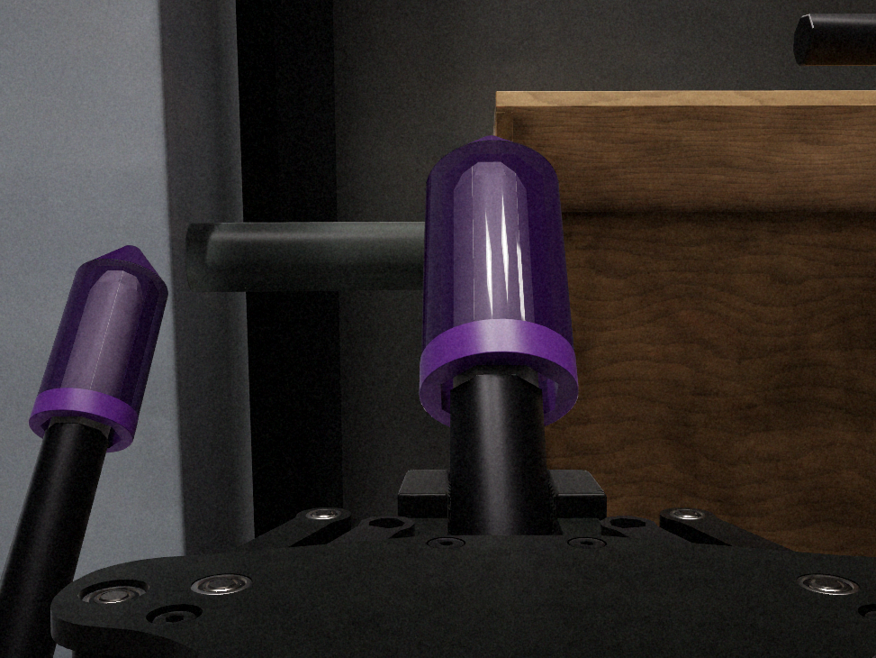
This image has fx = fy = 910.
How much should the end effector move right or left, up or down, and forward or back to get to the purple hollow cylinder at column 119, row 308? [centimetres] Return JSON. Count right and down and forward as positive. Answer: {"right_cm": -10.9, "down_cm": -3.1, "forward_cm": 12.0}
